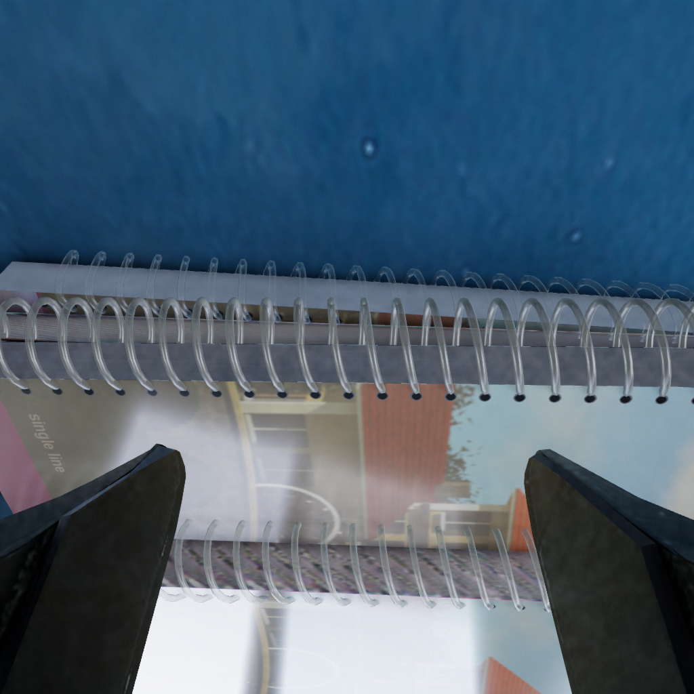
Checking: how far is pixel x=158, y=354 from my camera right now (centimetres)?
About 20.6 centimetres from the camera.

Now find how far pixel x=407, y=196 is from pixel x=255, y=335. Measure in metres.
roughly 0.070 metres

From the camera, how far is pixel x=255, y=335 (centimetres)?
Maybe 21.7 centimetres.

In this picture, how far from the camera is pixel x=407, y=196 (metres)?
Roughly 0.214 metres from the viewpoint.

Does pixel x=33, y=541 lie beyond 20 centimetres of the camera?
no

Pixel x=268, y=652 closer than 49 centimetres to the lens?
yes

